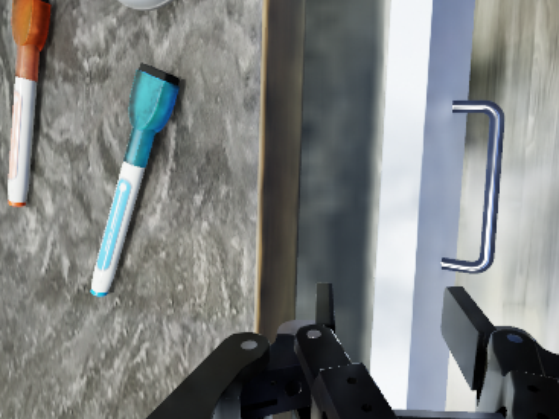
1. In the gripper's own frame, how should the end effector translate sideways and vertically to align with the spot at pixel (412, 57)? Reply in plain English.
The in-plane displacement from the gripper axis to the spot at pixel (412, 57) amounts to 1.4 centimetres to the right and 10.1 centimetres up.
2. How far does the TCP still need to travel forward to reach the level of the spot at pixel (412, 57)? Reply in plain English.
Still 4.7 centimetres.
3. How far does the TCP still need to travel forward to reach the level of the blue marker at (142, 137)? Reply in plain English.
Still 3.7 centimetres.
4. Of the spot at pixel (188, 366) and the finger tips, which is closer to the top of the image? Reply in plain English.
The finger tips are closer to the top edge than the spot at pixel (188, 366).
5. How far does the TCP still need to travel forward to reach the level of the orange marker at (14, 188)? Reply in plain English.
Still 7.5 centimetres.
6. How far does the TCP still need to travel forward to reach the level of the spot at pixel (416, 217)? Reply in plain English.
Still 2.9 centimetres.
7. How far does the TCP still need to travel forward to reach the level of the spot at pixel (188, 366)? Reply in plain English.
Still 1.5 centimetres.
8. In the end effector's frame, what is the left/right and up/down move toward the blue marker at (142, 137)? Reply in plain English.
The alignment correction needed for the blue marker at (142, 137) in the gripper's own frame is 11.1 centimetres to the left and 6.6 centimetres up.
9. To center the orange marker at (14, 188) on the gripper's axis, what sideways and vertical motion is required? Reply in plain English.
The offset is 20.7 centimetres to the left and 3.5 centimetres up.
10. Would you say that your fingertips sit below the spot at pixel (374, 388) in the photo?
No.
